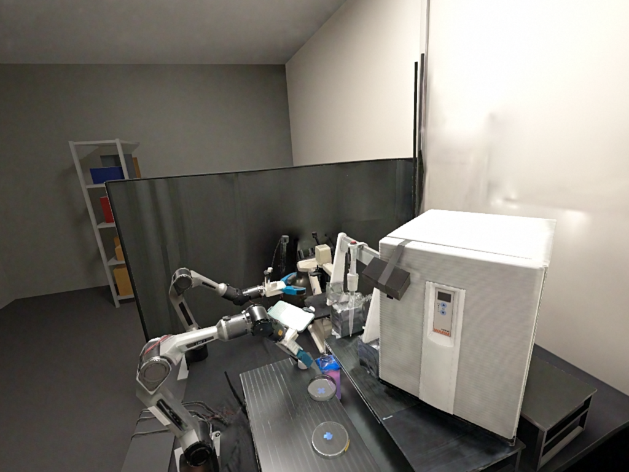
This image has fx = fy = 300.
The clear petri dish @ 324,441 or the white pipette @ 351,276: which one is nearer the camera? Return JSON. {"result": "clear petri dish"}
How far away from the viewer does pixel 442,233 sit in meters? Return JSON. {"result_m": 0.755}
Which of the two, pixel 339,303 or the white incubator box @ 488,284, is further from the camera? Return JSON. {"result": "pixel 339,303"}
